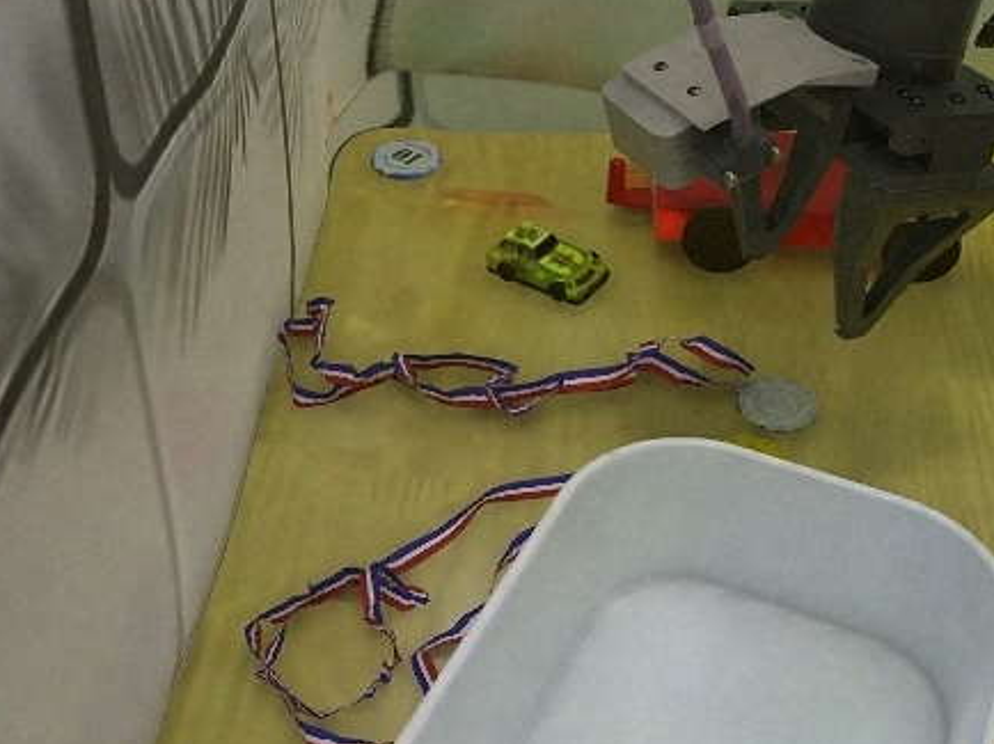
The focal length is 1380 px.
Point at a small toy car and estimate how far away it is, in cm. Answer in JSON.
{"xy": [514, 257], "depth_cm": 68.6}
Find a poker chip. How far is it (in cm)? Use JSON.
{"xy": [406, 156], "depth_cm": 77.6}
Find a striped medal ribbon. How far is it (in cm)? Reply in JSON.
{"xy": [539, 486], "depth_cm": 57.4}
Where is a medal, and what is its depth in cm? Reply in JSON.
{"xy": [674, 372], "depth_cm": 62.5}
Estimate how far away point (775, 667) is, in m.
0.507
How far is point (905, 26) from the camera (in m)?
0.456
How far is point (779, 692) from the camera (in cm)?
49.9
